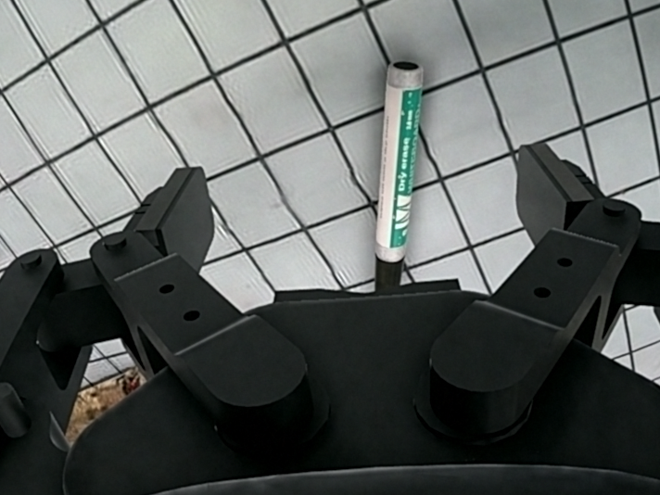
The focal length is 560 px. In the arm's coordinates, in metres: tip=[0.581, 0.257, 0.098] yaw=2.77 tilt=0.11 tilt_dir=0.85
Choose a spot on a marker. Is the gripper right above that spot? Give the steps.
Marker: at (401, 86)
Where the gripper would land: (366, 56)
Error right in the image ≈ 0.015 m
Error up in the image ≈ -0.009 m
Image right, in the arm's axes = (cos(yaw), sin(yaw)) = (cos(2.77), sin(2.77)) = (-0.932, 0.363)
Image up, in the arm's axes = (-sin(yaw), cos(yaw)) = (-0.363, -0.932)
Move = error right × image right + error up × image up = 0.015 × (-0.932, 0.363) + (-0.009) × (-0.363, -0.932) = (-0.011, 0.014) m
Goal = tip + move = (0.581, 0.257) + (-0.011, 0.014) = (0.570, 0.271) m
Distance to move = √((-0.011)² + 0.014²) = 0.018 m
Lined up (within 0.02 m)? 0.018 < 0.02, so yes
